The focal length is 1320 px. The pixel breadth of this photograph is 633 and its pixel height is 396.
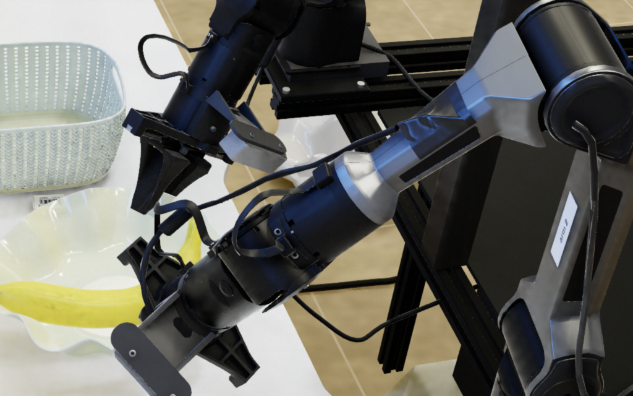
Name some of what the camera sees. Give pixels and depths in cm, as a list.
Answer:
- pale blue-green basket (67, 139): 134.1 cm

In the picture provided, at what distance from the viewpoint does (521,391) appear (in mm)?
1069

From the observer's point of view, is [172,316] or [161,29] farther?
[161,29]

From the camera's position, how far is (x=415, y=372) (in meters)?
1.90

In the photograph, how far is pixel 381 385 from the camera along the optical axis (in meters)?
2.26

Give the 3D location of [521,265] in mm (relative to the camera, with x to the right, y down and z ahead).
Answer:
(220, 73, 1413)

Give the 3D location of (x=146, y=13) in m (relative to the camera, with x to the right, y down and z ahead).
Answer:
(-0.218, -0.236, 1.684)

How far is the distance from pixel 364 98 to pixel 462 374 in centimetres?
49.0

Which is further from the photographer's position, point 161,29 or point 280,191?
point 161,29

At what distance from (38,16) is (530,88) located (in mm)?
947

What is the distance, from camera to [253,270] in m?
0.92

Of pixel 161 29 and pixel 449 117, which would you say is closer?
pixel 449 117

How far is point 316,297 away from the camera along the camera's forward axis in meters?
2.40

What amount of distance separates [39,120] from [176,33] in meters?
1.57

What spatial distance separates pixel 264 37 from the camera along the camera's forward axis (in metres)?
1.22

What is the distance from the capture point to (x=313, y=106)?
5.175ft

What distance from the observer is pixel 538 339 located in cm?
104.8

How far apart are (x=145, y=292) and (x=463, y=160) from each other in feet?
1.34
